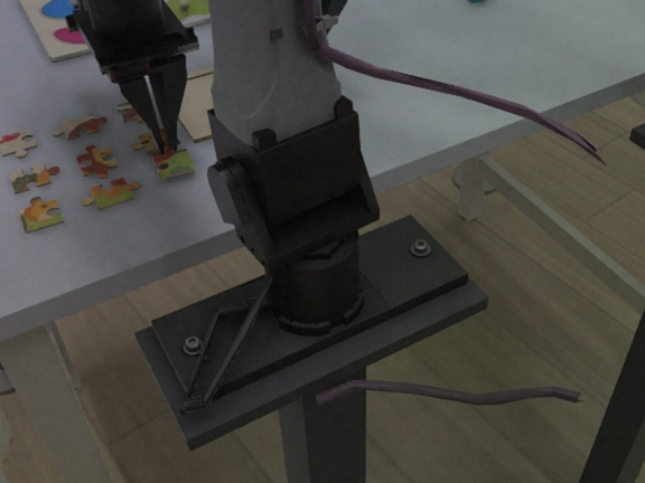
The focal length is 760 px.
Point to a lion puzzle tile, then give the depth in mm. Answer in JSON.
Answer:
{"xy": [120, 187], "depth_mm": 637}

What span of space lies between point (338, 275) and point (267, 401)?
9.0 cm

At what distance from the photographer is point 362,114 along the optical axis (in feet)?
2.320

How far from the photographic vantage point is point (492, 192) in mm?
1759

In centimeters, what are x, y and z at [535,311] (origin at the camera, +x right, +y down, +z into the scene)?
(42.1, 13.8, 149.4)

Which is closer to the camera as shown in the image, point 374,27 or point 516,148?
point 374,27

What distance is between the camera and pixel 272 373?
1.610 feet

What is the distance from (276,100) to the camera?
40.4cm

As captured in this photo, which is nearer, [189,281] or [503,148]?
[189,281]

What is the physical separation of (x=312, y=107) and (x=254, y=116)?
35mm

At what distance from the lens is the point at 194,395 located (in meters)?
0.468

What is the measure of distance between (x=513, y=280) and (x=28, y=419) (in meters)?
0.960

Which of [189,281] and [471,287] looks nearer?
[471,287]

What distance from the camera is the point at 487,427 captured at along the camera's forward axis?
1.307 meters

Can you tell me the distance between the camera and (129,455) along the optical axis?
1.297m

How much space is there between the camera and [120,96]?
74.3 centimetres

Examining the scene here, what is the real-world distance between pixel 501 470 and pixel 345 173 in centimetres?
94.0

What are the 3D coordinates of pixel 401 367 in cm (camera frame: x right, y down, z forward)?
(14.6, 23.3, 140.8)
